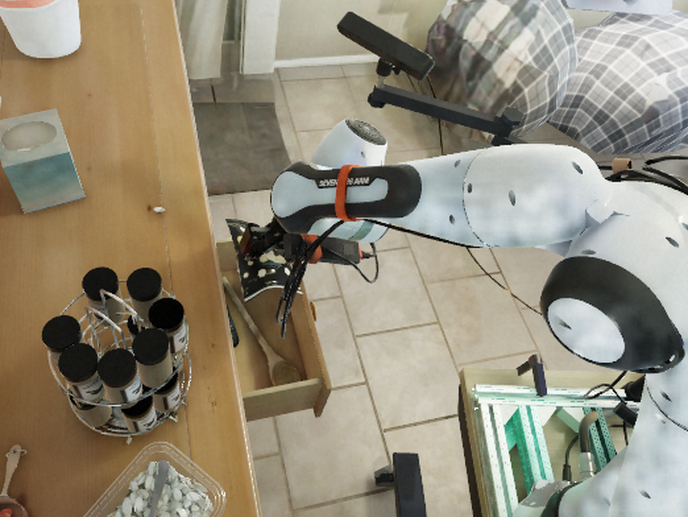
Query: Find the distance between the wooden spoon at pixel (280, 369) and the camera. Tell me briefly.
Result: Roughly 1231 mm from the viewpoint.
Query: Find the distance between the blue tissue box at pixel (30, 170) and the camera. Tell me briefly.
Result: Roughly 1031 mm from the viewpoint.
Query: Find the distance between the spice rack at pixel (114, 420) and the camera. Tell me briefly.
Result: Roughly 888 mm from the viewpoint.
Query: Please estimate the real-world length of the blue tissue box at pixel (30, 170), taking its longest visible dimension. Tell me briefly.
Result: Around 171 mm long.
